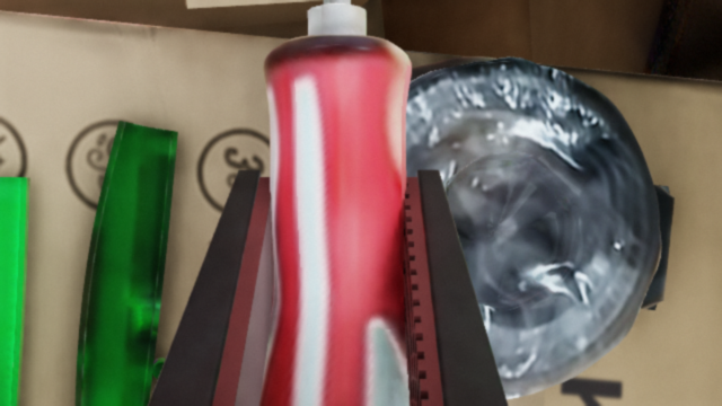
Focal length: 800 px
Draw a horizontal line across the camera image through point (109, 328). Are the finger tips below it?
no

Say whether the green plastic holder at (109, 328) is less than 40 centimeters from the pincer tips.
yes

